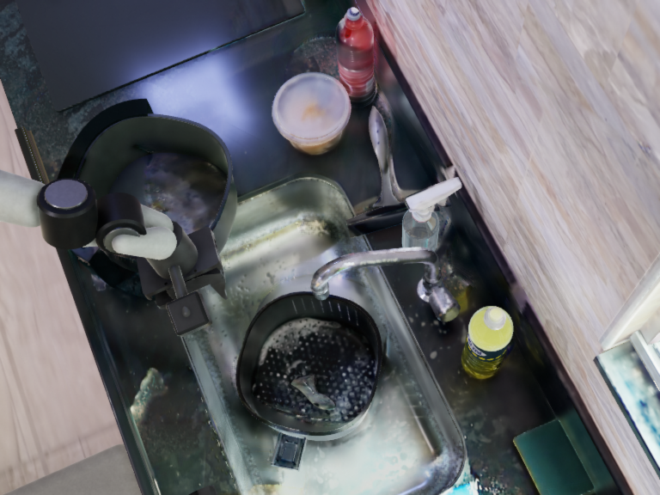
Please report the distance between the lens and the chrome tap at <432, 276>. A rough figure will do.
about 1.3 m
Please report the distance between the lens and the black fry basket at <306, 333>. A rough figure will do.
about 1.5 m
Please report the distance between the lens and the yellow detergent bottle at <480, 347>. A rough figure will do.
about 1.2 m
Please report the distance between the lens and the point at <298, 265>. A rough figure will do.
about 1.6 m
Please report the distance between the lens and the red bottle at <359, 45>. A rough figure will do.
about 1.4 m
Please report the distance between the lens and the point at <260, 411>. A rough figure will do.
about 1.5 m
